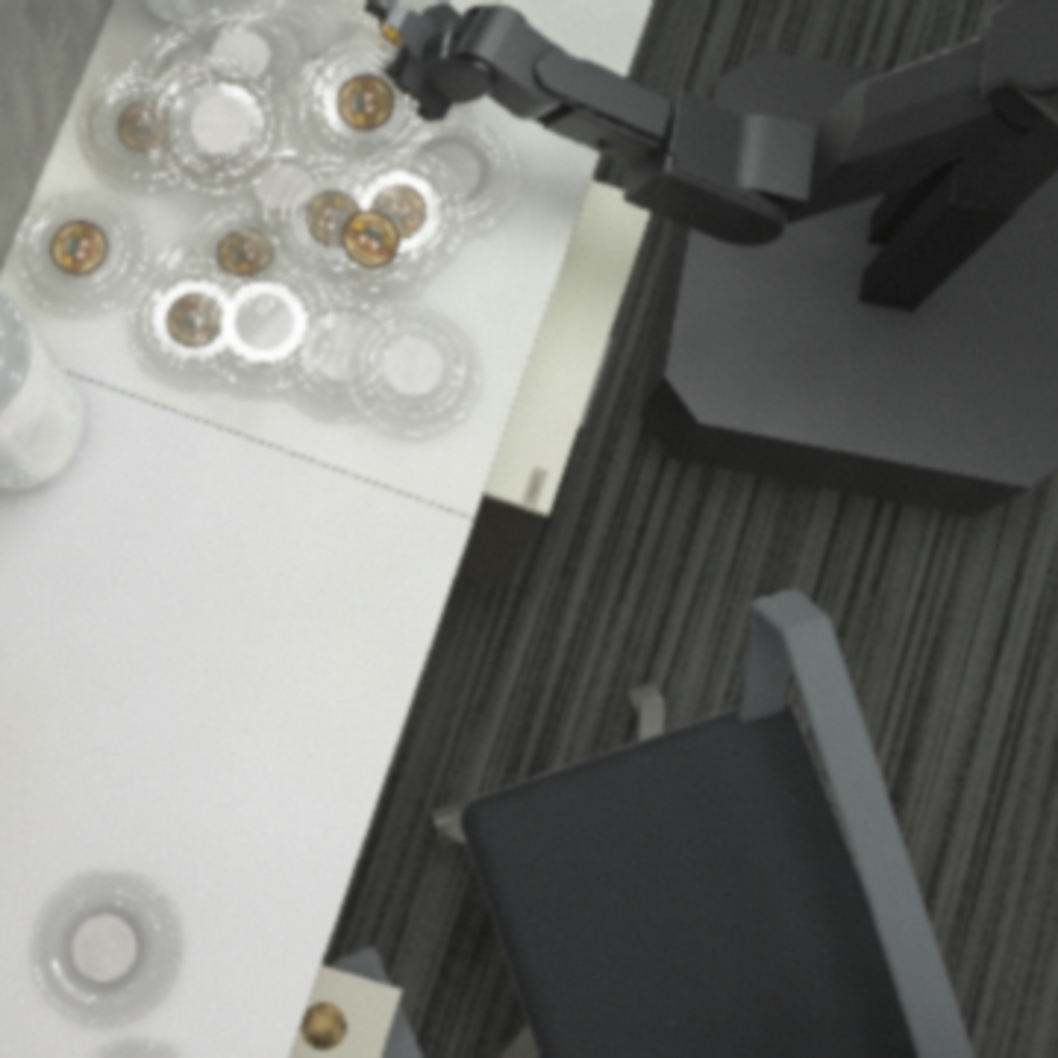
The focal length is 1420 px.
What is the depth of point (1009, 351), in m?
2.074
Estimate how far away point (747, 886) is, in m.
1.732
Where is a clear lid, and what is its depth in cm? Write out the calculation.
Pixel: (221, 274)
Opposite edges: (167, 333), (257, 243)
Span in the image = √((257 − 167)² + (333 − 243)²) = 127 px
Physical span ≈ 13.6 cm
Distance = focal length × physical span ÷ span in the image = 1420 × 13.6 ÷ 127 = 152.1 cm
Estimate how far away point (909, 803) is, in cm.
218.1
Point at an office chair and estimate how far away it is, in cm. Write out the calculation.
Pixel: (592, 868)
Opposite edges: (503, 947), (896, 817)
Span in the image = √((896 − 503)² + (947 − 817)²) = 414 px
Physical span ≈ 48.7 cm
Distance = focal length × physical span ÷ span in the image = 1420 × 48.7 ÷ 414 = 167.0 cm
